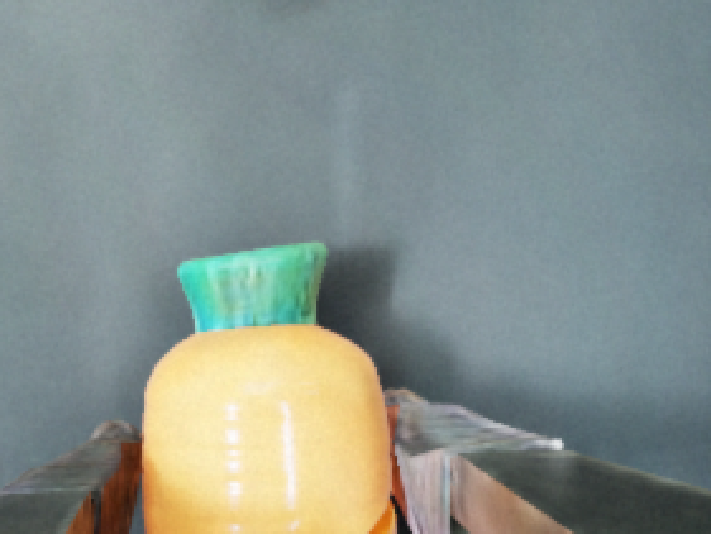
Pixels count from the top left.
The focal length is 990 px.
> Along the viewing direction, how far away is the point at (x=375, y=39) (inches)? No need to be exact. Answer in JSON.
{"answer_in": 6}
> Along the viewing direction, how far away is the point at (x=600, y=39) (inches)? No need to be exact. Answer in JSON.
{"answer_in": 7}
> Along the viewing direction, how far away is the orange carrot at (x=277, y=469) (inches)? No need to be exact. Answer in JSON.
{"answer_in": 5}
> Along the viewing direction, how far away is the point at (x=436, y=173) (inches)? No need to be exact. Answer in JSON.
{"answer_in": 6}
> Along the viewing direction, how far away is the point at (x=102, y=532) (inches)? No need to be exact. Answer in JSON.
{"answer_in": 5}
